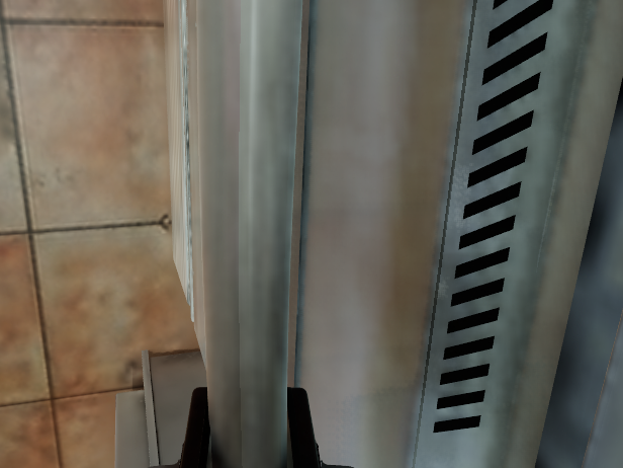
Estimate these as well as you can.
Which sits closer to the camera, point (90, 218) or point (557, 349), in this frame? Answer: point (557, 349)
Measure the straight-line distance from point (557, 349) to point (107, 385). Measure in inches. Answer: 41 in
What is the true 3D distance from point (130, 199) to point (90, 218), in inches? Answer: 3 in
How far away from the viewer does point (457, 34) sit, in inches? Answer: 5 in
